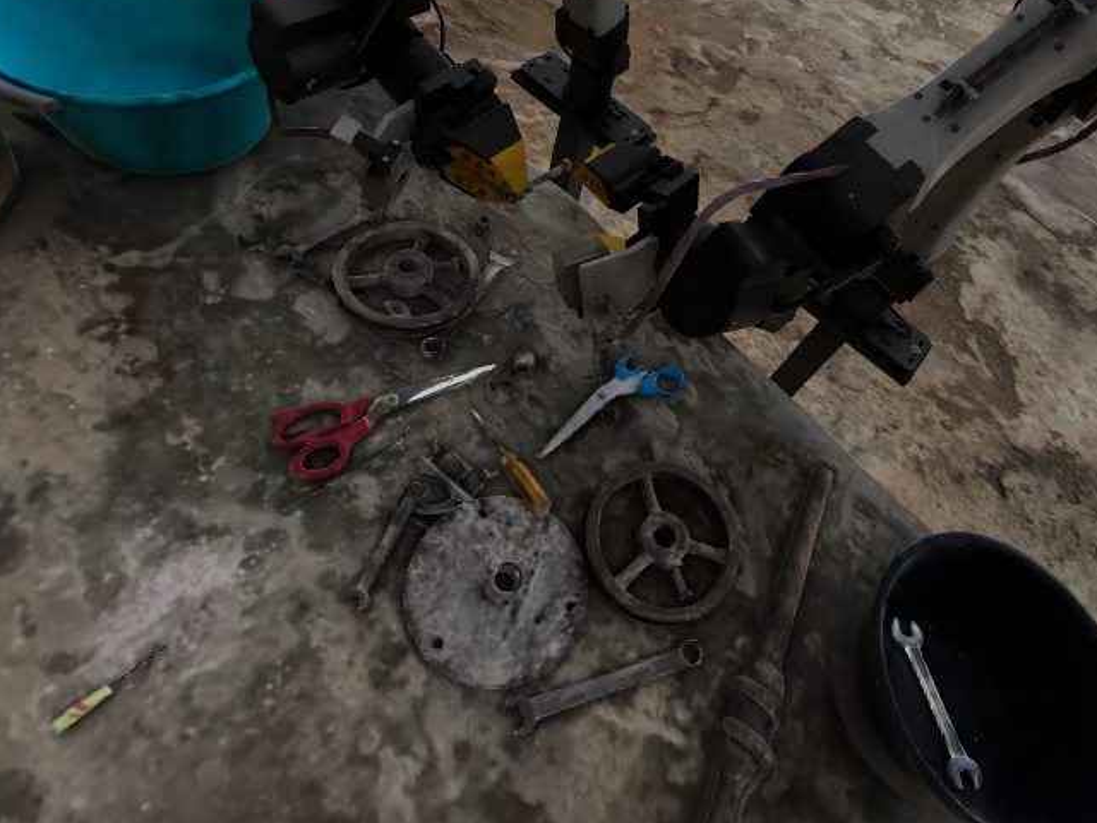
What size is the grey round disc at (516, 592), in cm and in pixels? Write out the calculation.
Physical size ~ 15.4 cm
Edge pixels: (404, 592), (587, 592)
Size in the image = 587 - 404 = 183 px
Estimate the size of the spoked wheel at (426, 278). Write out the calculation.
Physical size ~ 14.7 cm
Edge pixels: (332, 278), (479, 278)
Size in the image = 479 - 332 = 147 px
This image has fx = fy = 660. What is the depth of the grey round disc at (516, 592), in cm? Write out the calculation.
Distance = focal length * physical size / size in the image = 660 * 15.4 / 183 = 55.5 cm
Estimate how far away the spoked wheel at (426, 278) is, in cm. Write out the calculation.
Distance = focal length * physical size / size in the image = 660 * 14.7 / 147 = 66.0 cm
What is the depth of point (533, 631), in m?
0.56
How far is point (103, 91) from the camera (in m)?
0.76
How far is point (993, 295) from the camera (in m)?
1.82
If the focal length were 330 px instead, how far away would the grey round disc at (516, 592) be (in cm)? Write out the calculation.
Distance = focal length * physical size / size in the image = 330 * 15.4 / 183 = 27.8 cm
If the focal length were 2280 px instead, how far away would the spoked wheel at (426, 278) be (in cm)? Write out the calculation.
Distance = focal length * physical size / size in the image = 2280 * 14.7 / 147 = 228.0 cm
